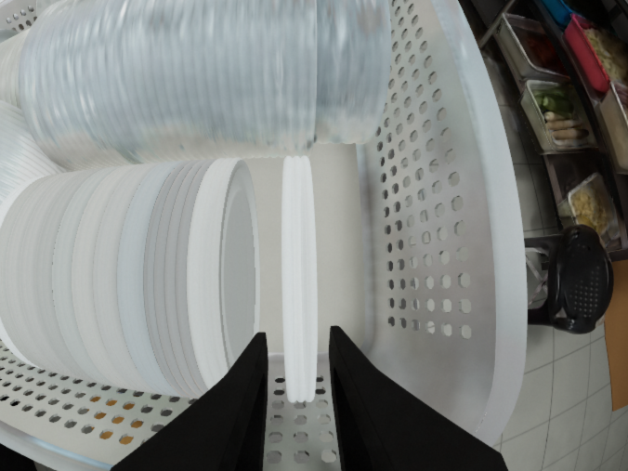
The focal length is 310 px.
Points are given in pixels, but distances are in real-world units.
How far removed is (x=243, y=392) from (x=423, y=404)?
1.61 inches

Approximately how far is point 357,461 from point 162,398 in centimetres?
12.5

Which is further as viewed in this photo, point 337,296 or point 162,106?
point 337,296

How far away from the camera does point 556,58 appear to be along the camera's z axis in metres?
1.007

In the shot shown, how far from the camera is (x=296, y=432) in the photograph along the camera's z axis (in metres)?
0.131

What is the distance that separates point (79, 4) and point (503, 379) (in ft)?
0.907

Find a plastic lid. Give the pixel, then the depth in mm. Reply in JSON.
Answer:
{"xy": [150, 319], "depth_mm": 94}

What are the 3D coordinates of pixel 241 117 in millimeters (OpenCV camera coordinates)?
(-34, -56, 139)

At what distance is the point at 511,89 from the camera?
1.264 meters

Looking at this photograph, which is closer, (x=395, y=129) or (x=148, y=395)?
(x=148, y=395)

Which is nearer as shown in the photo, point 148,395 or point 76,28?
point 76,28

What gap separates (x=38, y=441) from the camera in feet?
0.277

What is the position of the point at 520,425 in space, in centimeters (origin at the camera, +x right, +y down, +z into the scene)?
(92.3, 83.7, 100.0)

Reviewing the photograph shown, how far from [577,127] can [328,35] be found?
1.463 meters

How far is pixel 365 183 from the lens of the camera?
0.754 ft

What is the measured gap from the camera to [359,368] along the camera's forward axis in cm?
7.5

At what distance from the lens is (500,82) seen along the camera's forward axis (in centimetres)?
126.5

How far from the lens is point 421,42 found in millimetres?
152
